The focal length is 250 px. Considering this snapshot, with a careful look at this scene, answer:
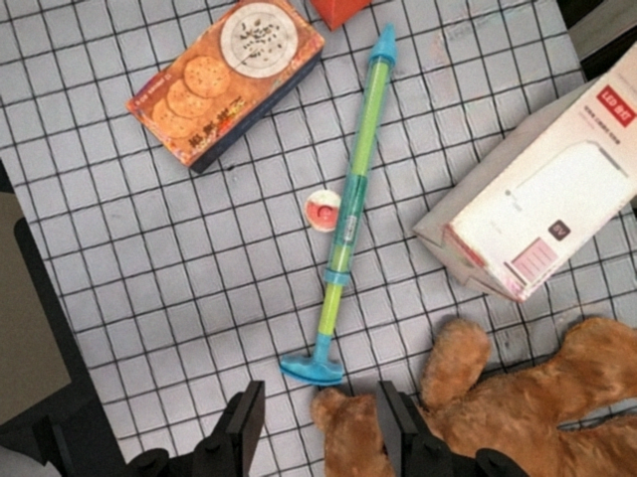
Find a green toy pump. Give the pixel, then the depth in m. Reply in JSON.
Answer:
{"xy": [356, 168], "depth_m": 0.280}

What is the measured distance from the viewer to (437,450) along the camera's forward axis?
0.08 m

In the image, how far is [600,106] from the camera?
0.23m

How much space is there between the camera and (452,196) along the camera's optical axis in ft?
0.94

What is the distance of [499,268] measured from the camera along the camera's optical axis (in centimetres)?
22.7

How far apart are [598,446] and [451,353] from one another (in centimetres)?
22.3

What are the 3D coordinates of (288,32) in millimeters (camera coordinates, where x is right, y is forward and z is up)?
(-32, 269, 219)

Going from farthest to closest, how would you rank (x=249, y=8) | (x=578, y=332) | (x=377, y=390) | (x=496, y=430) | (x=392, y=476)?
(x=578, y=332) → (x=249, y=8) → (x=496, y=430) → (x=392, y=476) → (x=377, y=390)

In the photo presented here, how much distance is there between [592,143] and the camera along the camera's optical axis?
8.92 inches

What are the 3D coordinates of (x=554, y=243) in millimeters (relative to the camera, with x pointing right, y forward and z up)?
(212, 228, -5)

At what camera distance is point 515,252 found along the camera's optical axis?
0.23 meters

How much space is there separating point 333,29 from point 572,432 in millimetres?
568

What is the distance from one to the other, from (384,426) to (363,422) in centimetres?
16.5

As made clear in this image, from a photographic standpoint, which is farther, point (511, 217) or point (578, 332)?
point (578, 332)

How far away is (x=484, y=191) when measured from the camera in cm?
22.6

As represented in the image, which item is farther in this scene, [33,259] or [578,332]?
[33,259]

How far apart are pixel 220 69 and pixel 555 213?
0.35 m

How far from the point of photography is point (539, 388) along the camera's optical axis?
0.884 ft
